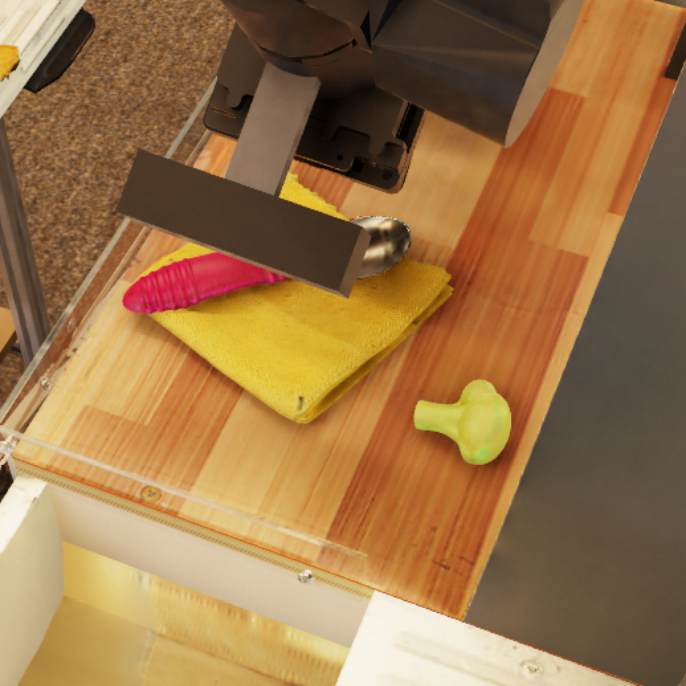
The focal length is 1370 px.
What's the distance from my viewpoint to the point at (386, 278)? Tell me briefly. Answer: Close to 61.7 centimetres.
What's the distance from my viewpoint to the green toy broccoli seen at (478, 437)? Tell me briefly. Answer: Close to 54.8 centimetres.
What's the distance from my viewpoint to the point at (50, 307)? Tell me briefly. Answer: Close to 127.7 centimetres.
What's the distance from my viewpoint to the point at (388, 284)? Tell me briefly. Answer: Close to 61.5 centimetres.
What's the distance from my viewpoint to the point at (219, 188)? Tell me briefly. Answer: Close to 50.4 centimetres.
What's the distance from my viewpoint to the point at (168, 45)? Tell me briefly. Answer: Close to 150.6 centimetres.
Of the point at (681, 64) and the point at (171, 439), which has the smaller depth? Tell me briefly. Answer: The point at (171, 439) is nearer.
What's the distance between the point at (168, 45) and the green toy broccoli seen at (478, 437)? Tell me briefly. Answer: Roughly 105.3 centimetres in a straight line.
